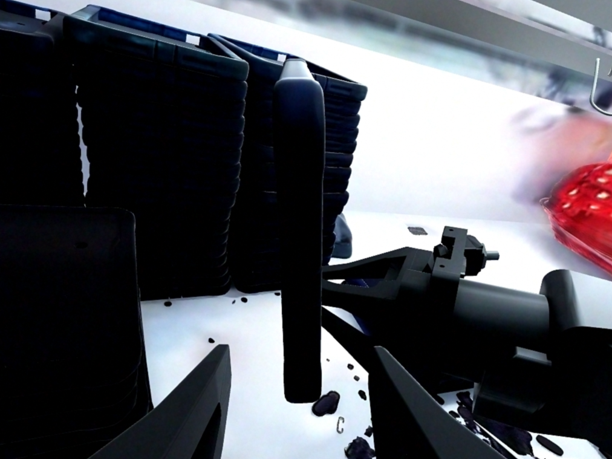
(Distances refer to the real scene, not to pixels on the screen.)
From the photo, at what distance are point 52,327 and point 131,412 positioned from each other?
2.95 inches

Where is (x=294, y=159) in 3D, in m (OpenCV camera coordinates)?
(-0.004, -0.023, 0.127)

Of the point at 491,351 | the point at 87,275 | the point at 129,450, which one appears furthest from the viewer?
the point at 87,275

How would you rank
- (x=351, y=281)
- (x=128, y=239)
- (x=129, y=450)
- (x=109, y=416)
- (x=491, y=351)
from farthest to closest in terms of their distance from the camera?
(x=351, y=281) → (x=128, y=239) → (x=109, y=416) → (x=491, y=351) → (x=129, y=450)

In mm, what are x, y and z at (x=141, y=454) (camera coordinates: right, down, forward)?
(-25, 35, 60)

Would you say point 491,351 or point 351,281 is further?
point 351,281

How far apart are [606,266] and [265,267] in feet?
2.789

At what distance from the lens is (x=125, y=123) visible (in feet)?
1.135

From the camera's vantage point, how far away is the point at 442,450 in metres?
0.062

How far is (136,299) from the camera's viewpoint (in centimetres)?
27.7

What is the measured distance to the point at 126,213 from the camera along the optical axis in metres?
0.375

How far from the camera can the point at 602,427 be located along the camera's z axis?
0.613 feet

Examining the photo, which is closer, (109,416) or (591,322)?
(591,322)

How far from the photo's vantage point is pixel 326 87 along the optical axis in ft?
1.392

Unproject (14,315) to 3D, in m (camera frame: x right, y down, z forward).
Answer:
(-0.180, 0.053, 0.240)

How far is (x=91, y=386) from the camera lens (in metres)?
0.223

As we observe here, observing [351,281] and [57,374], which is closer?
[57,374]

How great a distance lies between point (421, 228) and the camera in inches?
34.92

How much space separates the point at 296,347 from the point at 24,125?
1.093 ft

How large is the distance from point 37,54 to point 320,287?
1.087 ft

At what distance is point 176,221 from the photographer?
422mm

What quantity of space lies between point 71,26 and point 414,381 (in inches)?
13.53

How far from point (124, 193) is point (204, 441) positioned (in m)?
0.339
